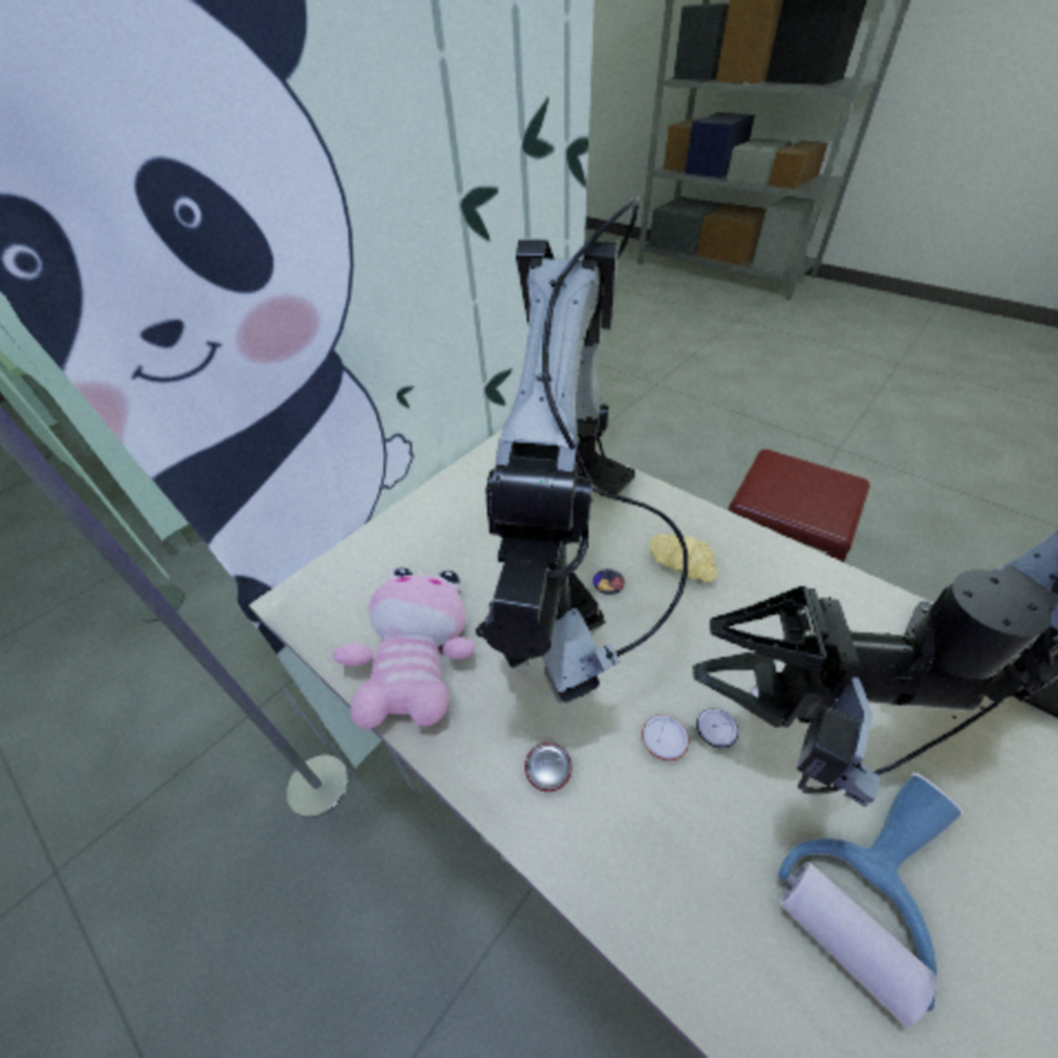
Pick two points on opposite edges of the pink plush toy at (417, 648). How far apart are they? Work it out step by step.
True size ≈ 16.6 cm
Opposite edges: (406, 714), (431, 575)
Size in the image = √((431 - 406)² + (714 - 575)²) = 141 px
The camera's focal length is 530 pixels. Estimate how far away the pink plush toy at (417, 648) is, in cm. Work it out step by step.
Distance = focal length × true size / size in the image = 530 × 16.6 / 141 = 62.4 cm
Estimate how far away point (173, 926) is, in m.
1.09
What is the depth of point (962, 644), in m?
0.37
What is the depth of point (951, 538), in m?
1.75
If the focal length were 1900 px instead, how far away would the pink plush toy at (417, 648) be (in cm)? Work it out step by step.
Distance = focal length × true size / size in the image = 1900 × 16.6 / 141 = 223.7 cm
